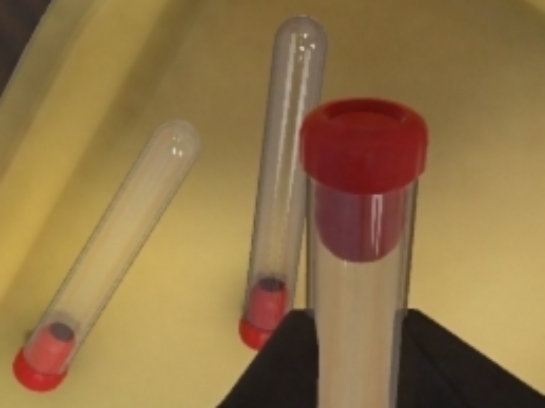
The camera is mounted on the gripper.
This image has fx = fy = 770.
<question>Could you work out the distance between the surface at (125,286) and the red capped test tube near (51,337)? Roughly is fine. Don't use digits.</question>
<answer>two centimetres</answer>
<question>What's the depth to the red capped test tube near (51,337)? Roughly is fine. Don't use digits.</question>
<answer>nineteen centimetres</answer>
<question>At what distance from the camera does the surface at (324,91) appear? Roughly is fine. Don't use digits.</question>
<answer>seventeen centimetres</answer>
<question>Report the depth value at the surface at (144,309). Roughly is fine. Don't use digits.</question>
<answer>twenty centimetres</answer>
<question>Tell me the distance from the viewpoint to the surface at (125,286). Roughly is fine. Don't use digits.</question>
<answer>twenty centimetres</answer>
